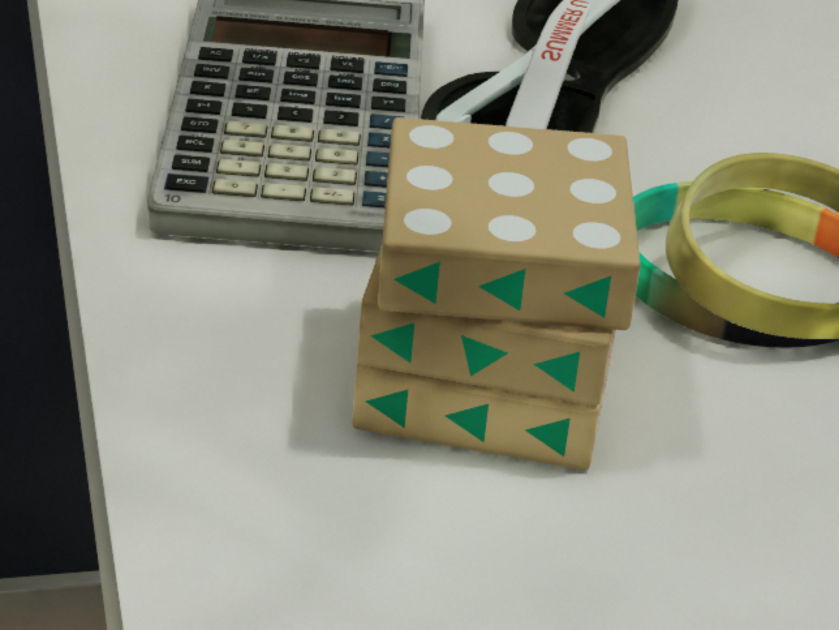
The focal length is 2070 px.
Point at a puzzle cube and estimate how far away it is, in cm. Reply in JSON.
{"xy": [481, 253], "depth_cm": 44.8}
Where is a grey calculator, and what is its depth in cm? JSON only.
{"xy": [288, 84], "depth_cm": 60.0}
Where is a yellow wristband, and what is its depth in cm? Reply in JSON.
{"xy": [679, 243], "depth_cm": 51.9}
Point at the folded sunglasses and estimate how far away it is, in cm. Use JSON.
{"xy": [563, 22], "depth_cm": 60.0}
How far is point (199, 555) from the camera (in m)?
0.444
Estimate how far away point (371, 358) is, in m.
0.470
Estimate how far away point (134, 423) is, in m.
0.481
